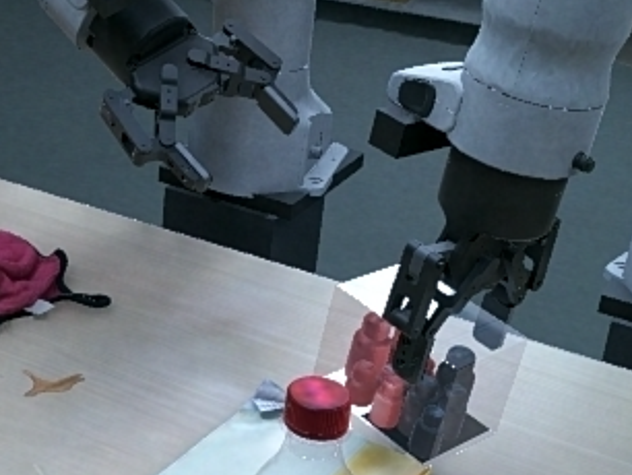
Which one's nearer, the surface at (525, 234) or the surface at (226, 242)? The surface at (525, 234) is in front.
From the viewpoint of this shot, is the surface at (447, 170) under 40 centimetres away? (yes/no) No.
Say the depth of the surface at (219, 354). Maybe 102.6 centimetres.
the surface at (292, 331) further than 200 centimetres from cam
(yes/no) No.
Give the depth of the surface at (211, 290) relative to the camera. 113.1 centimetres, roughly.
